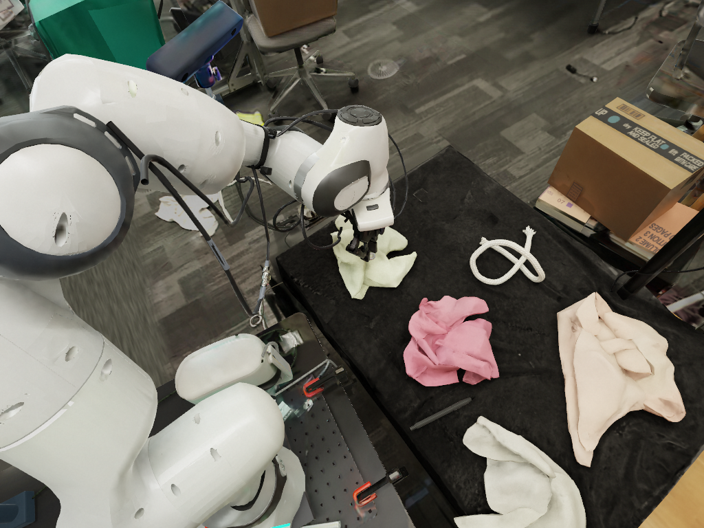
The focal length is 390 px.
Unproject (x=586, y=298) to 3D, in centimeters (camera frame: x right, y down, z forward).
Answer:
(48.2, 7.1, 79.8)

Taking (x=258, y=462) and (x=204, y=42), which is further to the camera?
(x=204, y=42)

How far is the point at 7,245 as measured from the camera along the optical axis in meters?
0.221

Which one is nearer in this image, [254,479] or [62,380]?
[62,380]

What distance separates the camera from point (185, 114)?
0.354 m

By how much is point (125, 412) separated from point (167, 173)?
0.214m

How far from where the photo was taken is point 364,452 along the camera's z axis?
2.560 feet

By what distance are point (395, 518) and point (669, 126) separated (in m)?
1.329

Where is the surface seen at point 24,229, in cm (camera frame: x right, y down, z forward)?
(-18.8, -2.0, 22.4)

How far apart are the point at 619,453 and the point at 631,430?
50mm

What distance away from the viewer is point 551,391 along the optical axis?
77.2cm

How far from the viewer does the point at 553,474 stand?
0.637 metres

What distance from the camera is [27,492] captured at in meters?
0.799

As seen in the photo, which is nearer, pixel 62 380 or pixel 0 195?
pixel 0 195

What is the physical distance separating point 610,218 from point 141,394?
4.632 feet

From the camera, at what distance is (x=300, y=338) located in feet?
3.020

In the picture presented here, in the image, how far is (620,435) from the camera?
2.359 feet
